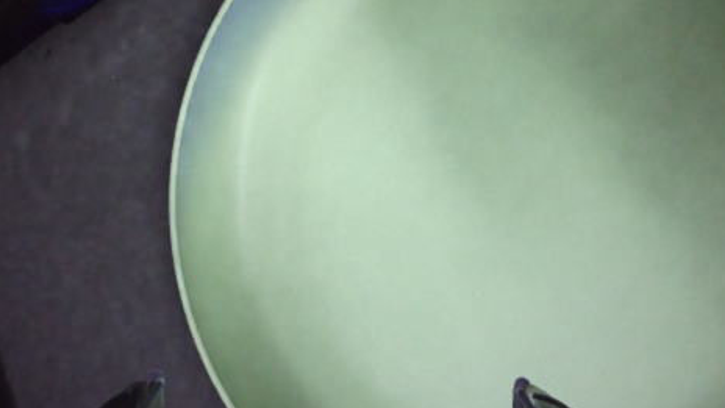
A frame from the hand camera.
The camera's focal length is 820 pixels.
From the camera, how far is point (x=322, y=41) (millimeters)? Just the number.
248
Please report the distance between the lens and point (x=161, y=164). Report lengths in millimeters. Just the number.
275
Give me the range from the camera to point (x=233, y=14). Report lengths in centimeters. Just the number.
23.8
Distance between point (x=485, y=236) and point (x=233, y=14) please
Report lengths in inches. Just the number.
3.8
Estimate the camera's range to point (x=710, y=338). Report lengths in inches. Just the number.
8.1
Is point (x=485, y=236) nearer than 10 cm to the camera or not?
no
